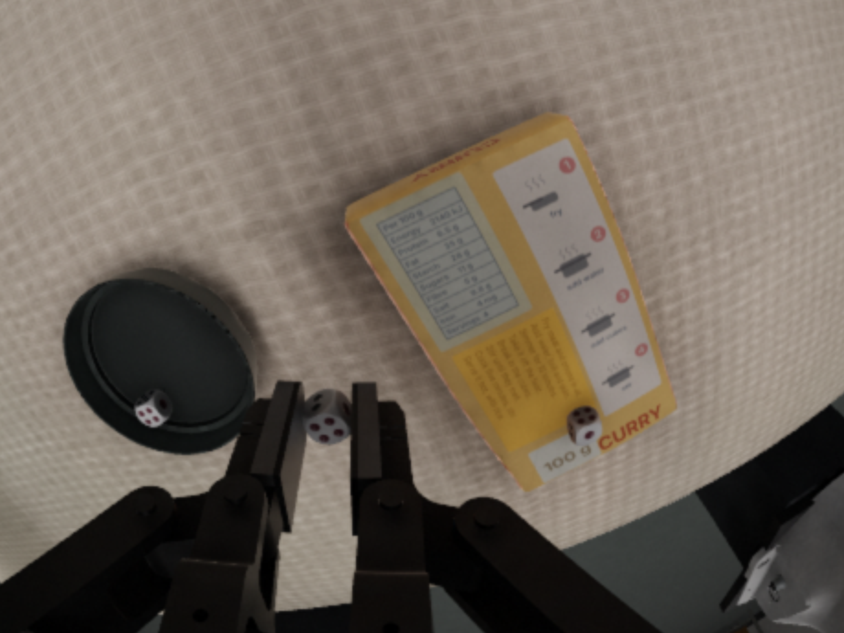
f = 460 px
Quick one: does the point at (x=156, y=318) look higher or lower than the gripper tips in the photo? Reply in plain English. The point at (x=156, y=318) is higher in the photo.
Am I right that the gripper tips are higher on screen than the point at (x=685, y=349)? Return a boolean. False.
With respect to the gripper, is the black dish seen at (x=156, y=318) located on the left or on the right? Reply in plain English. For the black dish, it's left.
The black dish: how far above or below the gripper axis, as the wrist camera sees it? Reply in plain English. Looks like 4 mm up.
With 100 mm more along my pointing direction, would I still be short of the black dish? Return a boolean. false
